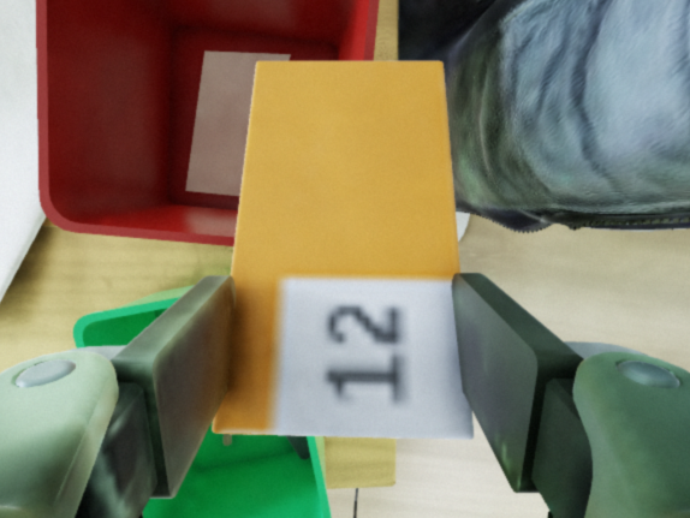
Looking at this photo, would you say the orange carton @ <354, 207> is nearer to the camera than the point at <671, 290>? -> yes
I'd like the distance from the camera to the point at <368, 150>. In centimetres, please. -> That's 9.7 centimetres.
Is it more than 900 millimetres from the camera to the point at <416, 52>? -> no
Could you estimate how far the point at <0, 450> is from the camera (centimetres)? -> The depth is 2.8 centimetres.
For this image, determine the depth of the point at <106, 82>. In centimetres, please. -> 18.3 centimetres, roughly.
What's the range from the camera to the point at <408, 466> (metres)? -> I'd estimate 1.300 metres.
